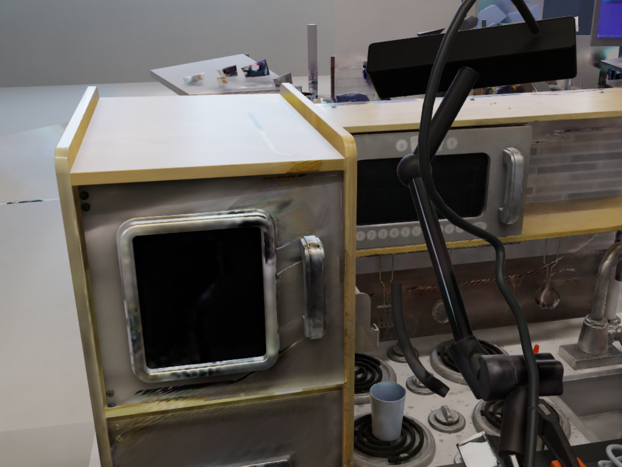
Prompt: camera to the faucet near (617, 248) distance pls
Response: Approximately 43.3 inches.

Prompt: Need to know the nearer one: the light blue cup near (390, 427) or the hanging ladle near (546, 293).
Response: The light blue cup.

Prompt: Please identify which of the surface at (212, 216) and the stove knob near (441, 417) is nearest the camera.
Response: The surface at (212, 216).

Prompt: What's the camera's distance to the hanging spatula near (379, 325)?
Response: Approximately 44.5 inches.

